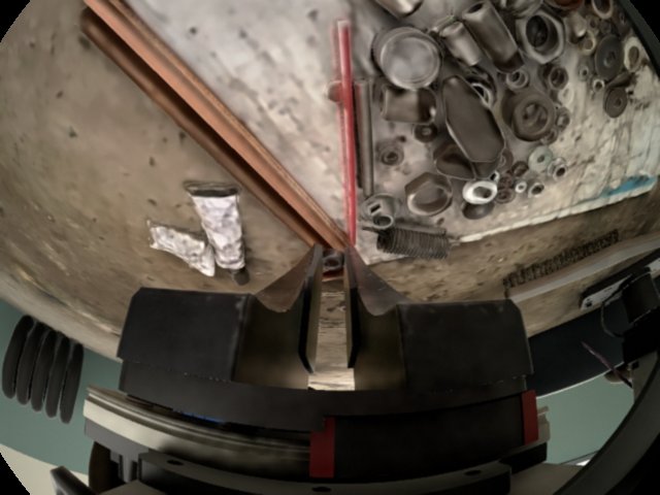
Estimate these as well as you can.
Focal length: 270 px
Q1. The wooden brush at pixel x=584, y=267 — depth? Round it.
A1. 16 cm

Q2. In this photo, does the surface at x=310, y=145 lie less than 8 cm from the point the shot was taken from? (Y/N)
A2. N

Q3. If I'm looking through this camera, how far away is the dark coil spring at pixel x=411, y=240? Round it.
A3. 15 cm

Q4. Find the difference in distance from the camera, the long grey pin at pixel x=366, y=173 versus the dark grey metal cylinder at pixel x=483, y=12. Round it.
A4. 7 cm

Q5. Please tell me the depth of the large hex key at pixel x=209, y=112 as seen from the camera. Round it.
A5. 9 cm

